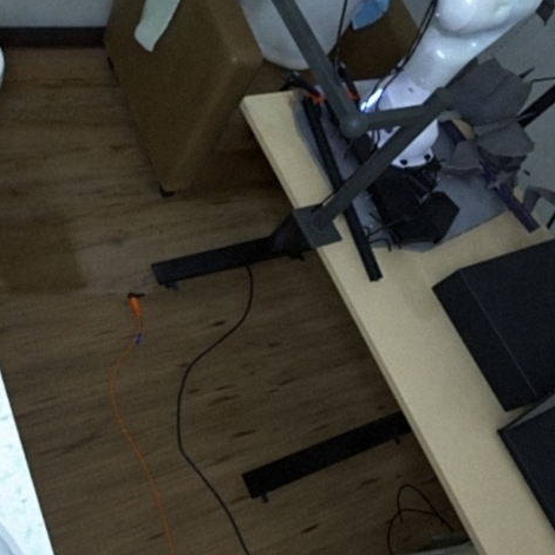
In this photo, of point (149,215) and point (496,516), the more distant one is point (149,215).
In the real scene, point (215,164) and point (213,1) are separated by 1.8 ft, point to point.
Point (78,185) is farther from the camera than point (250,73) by 1.0 ft.
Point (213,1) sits 5.9 ft from the camera.
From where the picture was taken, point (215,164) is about 7.2 ft away.
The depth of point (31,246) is 6.3 ft.
